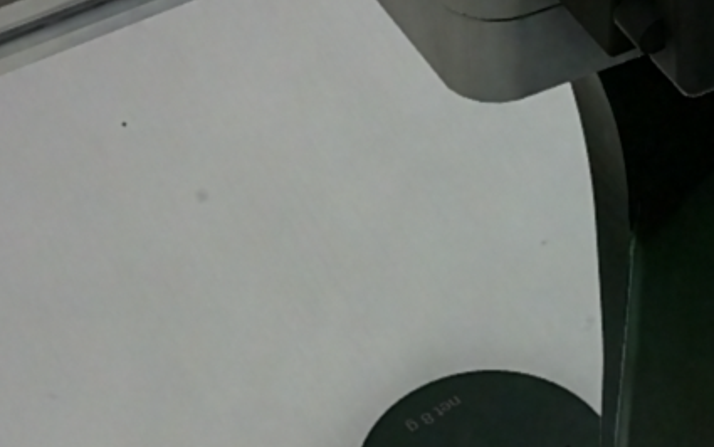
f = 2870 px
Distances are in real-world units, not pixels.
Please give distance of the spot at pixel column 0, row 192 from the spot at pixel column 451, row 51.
approx. 0.479 meters
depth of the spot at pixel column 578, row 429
approx. 0.658 meters
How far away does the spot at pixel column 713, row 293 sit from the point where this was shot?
approx. 0.401 meters
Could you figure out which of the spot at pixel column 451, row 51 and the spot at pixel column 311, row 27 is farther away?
the spot at pixel column 311, row 27
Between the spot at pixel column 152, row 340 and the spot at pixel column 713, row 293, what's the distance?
approx. 0.335 meters
